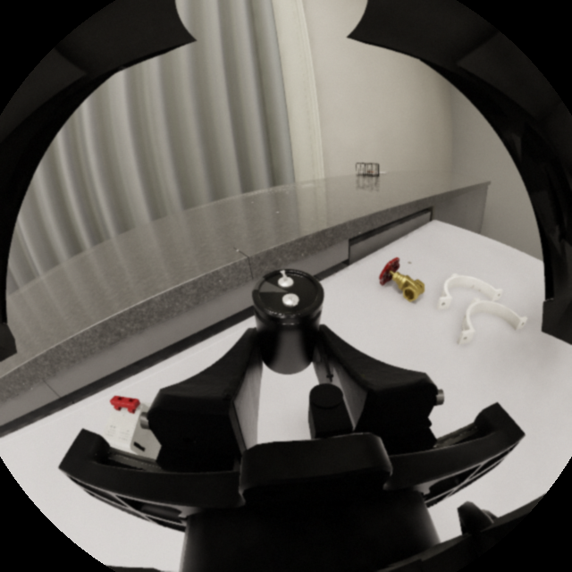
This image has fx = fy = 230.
As for the black cylindrical capacitor at (279, 329) and the brass gate valve at (408, 292), the farther away is the brass gate valve.
The depth gap between the point at (298, 428) and the farther white pipe clamp at (484, 307) is 2.9 in.
Judging by eye, the point at (123, 411) is 5.4 in from the camera.
Relative to the camera, the point at (444, 385) sits at a depth of 7.4 in.
From the lens, the point at (468, 411) is about 6.1 in away.
The z-distance from the camera to the point at (300, 264) is 14.6 in.
The camera sees the point at (489, 342) at a depth of 8.5 in.
